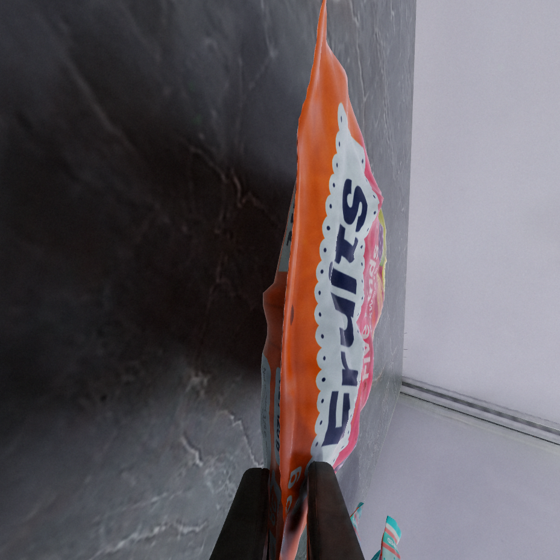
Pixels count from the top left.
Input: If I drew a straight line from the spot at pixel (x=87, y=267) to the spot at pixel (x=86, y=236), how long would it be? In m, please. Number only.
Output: 0.007
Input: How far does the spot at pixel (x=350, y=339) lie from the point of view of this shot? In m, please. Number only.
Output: 0.108
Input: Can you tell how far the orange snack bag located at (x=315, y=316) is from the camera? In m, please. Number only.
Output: 0.091
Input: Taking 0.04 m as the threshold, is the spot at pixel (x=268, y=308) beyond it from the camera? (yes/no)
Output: Yes.
